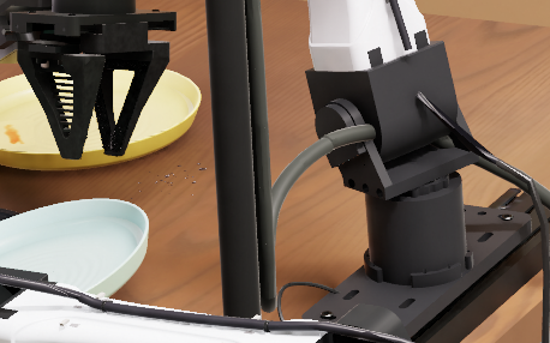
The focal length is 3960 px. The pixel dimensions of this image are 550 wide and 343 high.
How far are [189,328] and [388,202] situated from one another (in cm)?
51.2

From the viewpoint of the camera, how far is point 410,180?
8.177ft

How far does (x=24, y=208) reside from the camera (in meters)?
2.816

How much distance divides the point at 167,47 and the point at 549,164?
0.983 feet

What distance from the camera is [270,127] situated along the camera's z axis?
9.585ft

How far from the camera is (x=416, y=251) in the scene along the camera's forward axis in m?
2.506

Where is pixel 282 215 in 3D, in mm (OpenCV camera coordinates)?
(5, 31, 2764)

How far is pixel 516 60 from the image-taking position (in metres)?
3.009

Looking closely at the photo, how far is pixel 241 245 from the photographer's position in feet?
7.442

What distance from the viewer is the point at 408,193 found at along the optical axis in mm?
2500

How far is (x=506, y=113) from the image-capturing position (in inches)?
114.52

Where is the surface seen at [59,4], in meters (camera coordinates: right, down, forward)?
(-0.146, -0.113, 2.676)

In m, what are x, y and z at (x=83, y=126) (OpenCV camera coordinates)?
(-0.129, -0.030, 2.671)

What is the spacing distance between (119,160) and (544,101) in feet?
1.048

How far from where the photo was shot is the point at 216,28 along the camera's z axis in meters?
2.214
